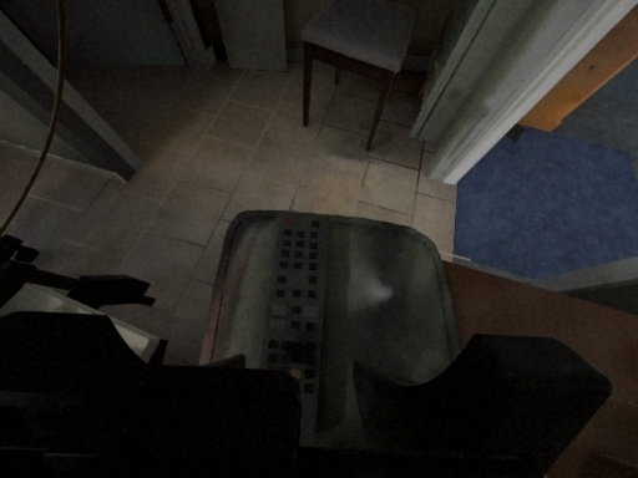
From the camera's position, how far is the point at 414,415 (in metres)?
0.072

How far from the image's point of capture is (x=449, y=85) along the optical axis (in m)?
1.158

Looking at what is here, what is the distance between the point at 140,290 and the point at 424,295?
1.676 ft

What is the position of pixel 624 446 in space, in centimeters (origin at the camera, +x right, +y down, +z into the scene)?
(24.4, 16.6, 19.2)

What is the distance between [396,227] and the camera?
242 mm

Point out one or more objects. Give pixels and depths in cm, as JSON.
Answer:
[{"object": "chair", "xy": [383, 49], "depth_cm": 99.3}]

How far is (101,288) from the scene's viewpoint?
382 mm

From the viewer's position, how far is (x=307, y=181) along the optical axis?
1.309 m

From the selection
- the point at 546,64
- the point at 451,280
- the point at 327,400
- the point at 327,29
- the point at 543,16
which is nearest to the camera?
the point at 327,400

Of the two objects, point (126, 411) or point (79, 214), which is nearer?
point (126, 411)

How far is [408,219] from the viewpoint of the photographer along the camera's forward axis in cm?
125.4

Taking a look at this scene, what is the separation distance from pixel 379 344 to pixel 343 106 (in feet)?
5.398

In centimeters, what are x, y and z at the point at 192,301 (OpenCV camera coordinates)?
(-54.6, 27.2, 103.8)

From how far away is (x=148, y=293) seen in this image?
1041 millimetres

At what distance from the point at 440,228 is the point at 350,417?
124.3 cm

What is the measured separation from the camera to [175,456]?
2.8cm

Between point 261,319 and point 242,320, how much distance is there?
1.5 cm

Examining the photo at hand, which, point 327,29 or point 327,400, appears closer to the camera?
point 327,400
